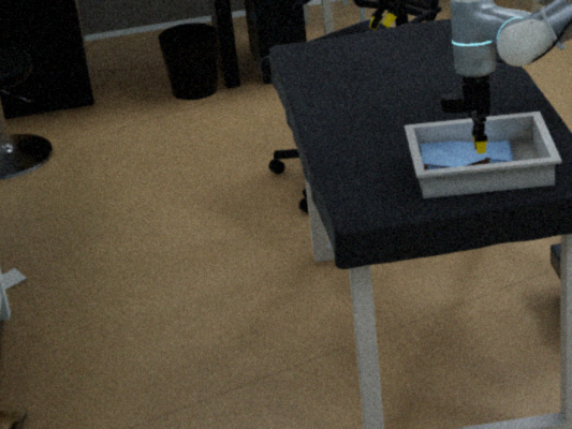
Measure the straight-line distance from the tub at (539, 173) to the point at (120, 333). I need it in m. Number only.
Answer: 1.60
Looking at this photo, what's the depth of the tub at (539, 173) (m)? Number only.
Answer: 3.32
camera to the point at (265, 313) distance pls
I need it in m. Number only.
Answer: 4.34
